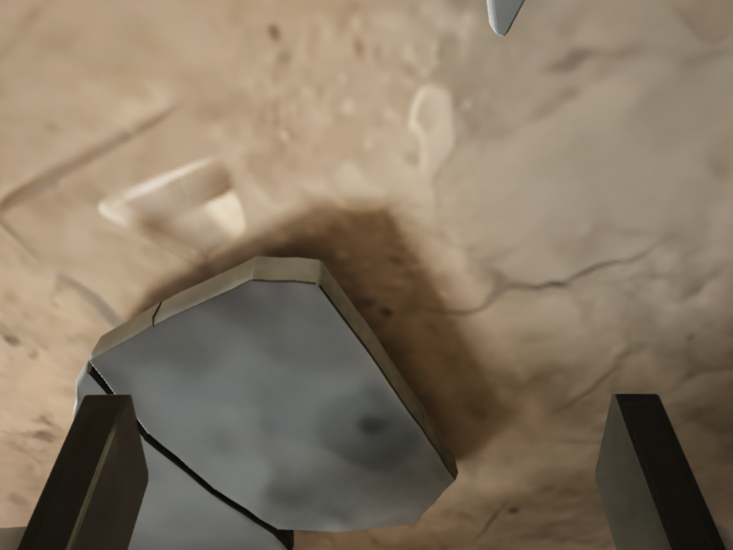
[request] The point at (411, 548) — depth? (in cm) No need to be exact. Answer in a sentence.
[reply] I'd say 56 centimetres.
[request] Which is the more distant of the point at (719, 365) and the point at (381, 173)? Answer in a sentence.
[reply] The point at (719, 365) is farther.
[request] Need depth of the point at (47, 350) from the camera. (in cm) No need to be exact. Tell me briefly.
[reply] Maybe 44 centimetres.
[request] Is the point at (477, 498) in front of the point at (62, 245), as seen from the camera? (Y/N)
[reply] N
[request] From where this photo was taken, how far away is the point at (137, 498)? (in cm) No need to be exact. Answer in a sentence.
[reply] It's roughly 14 centimetres from the lens.
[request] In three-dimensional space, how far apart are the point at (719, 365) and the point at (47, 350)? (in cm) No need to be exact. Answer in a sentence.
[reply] My estimate is 38 centimetres.
